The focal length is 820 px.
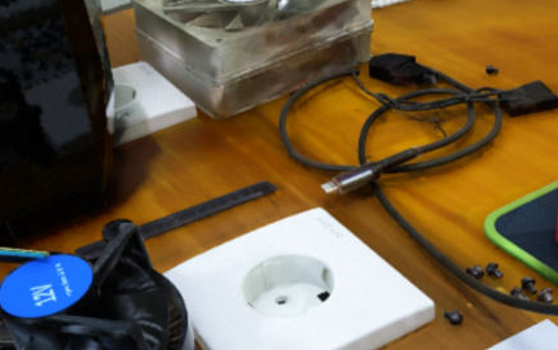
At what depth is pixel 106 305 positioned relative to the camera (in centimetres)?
28.9

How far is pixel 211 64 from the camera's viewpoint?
47.2 cm

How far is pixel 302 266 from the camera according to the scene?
35.7 cm

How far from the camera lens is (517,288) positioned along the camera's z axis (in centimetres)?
33.0

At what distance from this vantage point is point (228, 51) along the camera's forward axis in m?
0.468

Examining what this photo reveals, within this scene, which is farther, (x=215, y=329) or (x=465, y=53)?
(x=465, y=53)

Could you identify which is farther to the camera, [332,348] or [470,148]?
[470,148]

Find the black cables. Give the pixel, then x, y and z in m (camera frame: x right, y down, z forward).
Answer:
[411,77], at (0.078, -0.058, 0.488)

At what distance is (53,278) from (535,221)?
0.209 metres

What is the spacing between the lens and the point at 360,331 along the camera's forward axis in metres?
0.311

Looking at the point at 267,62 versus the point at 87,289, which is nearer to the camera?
the point at 87,289

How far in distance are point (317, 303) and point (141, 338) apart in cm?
10.4

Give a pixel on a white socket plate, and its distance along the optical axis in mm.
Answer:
[297, 329], 315 mm

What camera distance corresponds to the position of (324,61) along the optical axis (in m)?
0.512

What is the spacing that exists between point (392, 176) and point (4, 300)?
20.8cm

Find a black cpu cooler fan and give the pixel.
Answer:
(111, 344)

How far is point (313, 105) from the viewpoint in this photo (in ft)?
1.614

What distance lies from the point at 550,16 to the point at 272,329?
0.344 m

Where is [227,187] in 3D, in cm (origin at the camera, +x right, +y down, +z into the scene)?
(-2.7, 0.6, 42.8)

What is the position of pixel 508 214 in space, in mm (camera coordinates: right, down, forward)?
(103, 18, 374)
